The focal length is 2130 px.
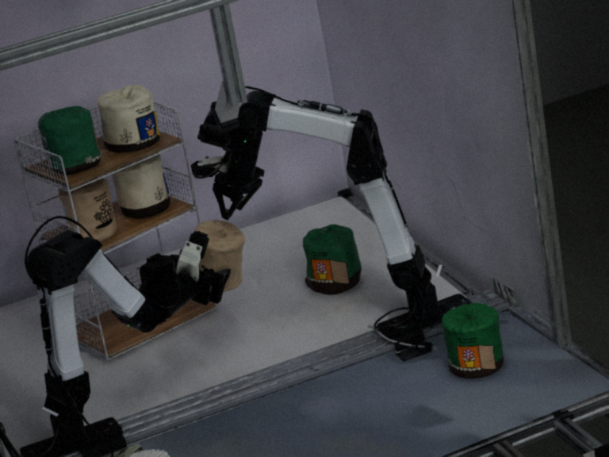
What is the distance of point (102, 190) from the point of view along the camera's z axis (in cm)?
457.6

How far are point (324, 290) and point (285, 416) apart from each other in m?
0.530

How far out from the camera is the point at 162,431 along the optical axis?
4.314 meters

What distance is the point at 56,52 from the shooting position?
3.694 meters

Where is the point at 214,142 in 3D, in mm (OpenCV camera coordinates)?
(-185, -177, 4369)

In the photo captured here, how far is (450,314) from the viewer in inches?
170.24

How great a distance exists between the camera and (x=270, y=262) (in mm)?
4964

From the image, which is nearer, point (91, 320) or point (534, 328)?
point (534, 328)

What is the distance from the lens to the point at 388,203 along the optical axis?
4.403m

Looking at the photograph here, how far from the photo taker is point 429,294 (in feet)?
14.691

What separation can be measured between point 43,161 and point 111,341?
42.4 centimetres

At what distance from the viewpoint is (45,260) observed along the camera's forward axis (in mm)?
4137

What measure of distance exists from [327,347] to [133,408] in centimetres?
43.0

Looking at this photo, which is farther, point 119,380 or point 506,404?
point 119,380

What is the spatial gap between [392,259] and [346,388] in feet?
0.964

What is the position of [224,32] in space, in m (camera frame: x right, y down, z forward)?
(-0.144, -0.351, 3.805)

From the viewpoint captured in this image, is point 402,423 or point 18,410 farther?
point 18,410

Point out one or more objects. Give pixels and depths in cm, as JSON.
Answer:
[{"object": "shelf", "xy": [127, 230], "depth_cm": 463.4}, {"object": "green cylinder", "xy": [334, 253], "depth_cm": 470.9}, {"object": "off-white cylinder", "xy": [124, 106], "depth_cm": 455.9}]
